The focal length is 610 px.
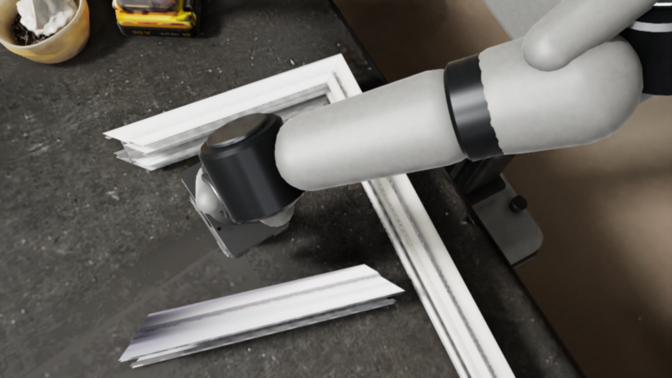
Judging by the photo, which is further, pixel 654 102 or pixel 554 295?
pixel 654 102

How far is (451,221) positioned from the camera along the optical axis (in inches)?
30.56

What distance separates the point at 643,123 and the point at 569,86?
1.826 m

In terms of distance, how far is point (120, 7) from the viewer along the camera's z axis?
78.9 centimetres

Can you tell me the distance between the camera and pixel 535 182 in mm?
1825

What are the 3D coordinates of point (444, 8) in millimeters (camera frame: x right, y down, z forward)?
(362, -603, 2045)

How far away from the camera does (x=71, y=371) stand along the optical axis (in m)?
0.669

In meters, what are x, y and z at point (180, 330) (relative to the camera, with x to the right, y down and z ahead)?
(-0.160, 0.146, 0.632)

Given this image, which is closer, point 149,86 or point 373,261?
point 373,261

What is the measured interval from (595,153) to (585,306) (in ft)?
1.584

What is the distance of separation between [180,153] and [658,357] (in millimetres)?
1477

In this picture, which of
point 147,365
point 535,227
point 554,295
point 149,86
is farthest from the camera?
point 554,295

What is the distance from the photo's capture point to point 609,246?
1.766 metres

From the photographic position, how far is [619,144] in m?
1.902

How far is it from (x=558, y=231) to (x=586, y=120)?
152.8 cm

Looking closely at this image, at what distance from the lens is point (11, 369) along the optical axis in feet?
2.177

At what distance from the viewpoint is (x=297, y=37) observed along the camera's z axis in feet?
2.833
